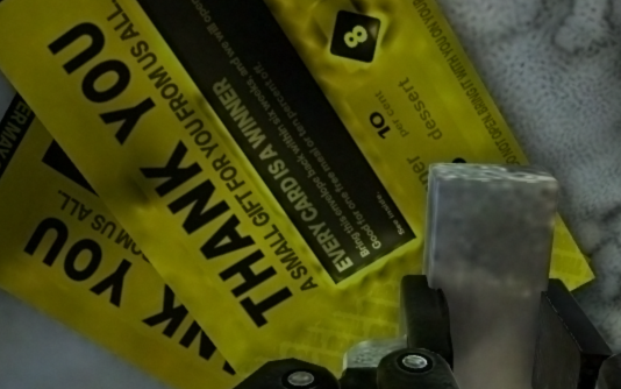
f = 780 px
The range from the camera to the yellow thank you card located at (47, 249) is 22.2cm.
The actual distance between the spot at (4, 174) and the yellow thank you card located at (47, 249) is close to 2.4cm.
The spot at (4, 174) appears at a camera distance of 21.6cm.
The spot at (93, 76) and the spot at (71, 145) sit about 2.0cm from each other.
